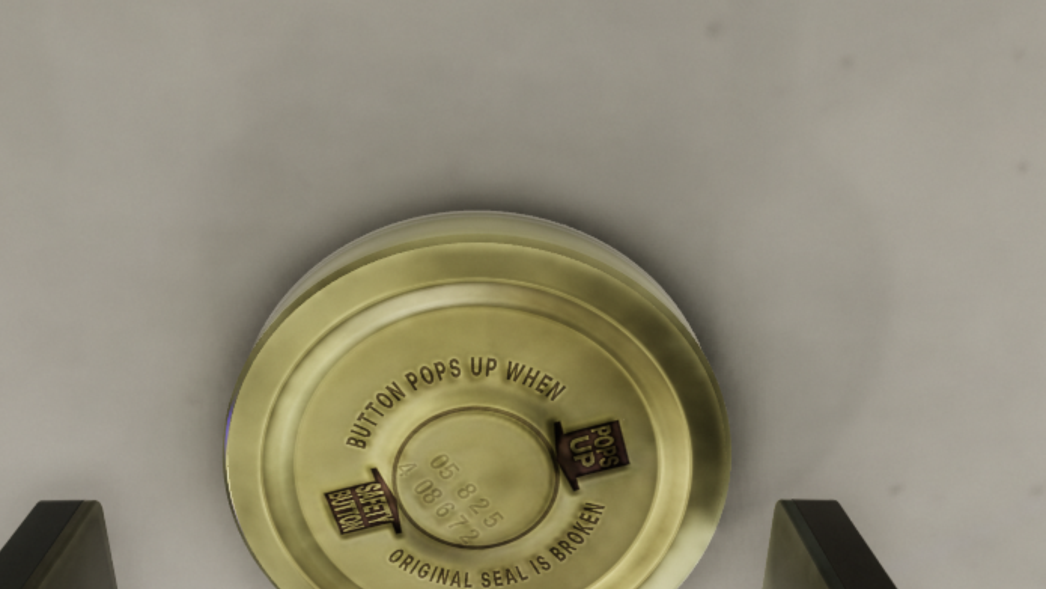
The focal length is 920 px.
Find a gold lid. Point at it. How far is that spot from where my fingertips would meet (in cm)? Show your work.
Where the fingertips would meet: pixel (441, 524), depth ≈ 12.1 cm
Gold lid: pixel (452, 496), depth ≈ 12.0 cm
Forward = object depth - fingertip depth = 12.0 - 12.1 = -0.1 cm
Right of the fingertips ≈ 0.1 cm
Down from the fingertips ≈ -0.4 cm
Distance = √(forward² + right² + down²) = √((-0.1)² + 0.1² + (-0.4)²) = 0.4 cm
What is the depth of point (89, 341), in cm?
12.2
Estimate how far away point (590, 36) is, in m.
0.106
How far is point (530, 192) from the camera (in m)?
0.114
